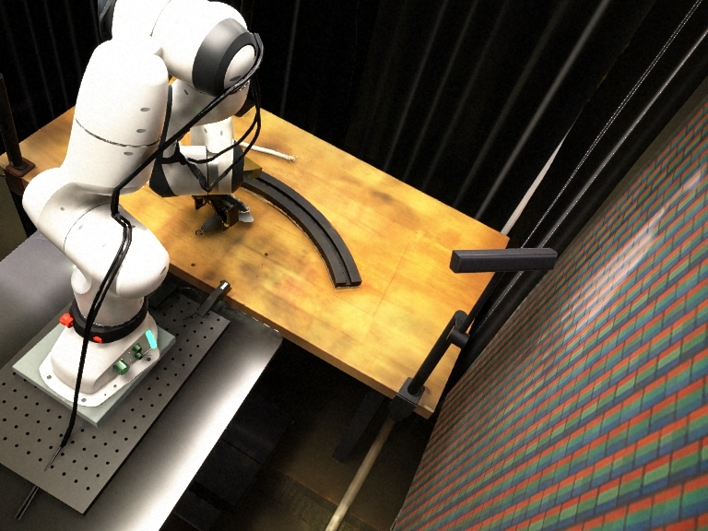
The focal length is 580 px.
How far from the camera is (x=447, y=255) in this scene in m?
1.529

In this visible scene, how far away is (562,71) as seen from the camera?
1.372 metres

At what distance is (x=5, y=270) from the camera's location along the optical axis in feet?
4.017

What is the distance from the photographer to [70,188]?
0.794 metres

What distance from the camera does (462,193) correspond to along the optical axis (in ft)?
5.918

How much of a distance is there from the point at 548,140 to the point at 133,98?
1086mm

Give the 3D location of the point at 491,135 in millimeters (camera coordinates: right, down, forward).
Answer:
(387, -367, 1625)

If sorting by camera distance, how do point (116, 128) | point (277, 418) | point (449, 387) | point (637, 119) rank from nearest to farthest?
point (116, 128) → point (637, 119) → point (449, 387) → point (277, 418)

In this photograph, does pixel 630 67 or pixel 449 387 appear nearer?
pixel 630 67

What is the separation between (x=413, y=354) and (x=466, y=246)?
385mm

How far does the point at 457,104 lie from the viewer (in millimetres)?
1628

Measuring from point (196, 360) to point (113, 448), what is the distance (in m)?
0.222

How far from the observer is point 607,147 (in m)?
1.180

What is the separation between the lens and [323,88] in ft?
5.917

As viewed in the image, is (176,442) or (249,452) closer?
(176,442)

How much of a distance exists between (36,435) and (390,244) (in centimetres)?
89.1

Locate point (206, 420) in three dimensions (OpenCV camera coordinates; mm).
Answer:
(-288, 304, 1131)

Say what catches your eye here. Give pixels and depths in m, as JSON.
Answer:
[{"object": "black curved track", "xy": [293, 207], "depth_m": 1.470}]
